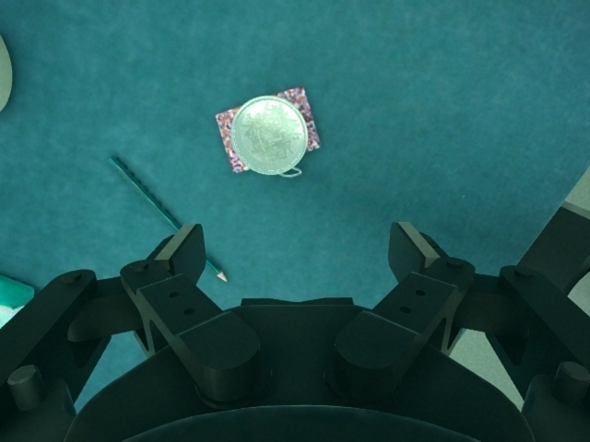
**For alignment with the spot at (x=367, y=65), how should the TCP move across and up or down in its own frame?**
Right 61 mm; up 86 mm

**Estimate the straight-line distance from the gripper tips to the pencil at (x=123, y=173).**
233 mm

**How far ahead along the tool axis is the spot at (x=552, y=123) from the TCP?**
167 mm

**For a straight-on approach to the spot at (x=552, y=123), what lateral and vertical repositioning does the gripper need first?**
Right 233 mm; up 38 mm

**I'm aiming for the spot at (x=408, y=6): left or right from here?**
Right

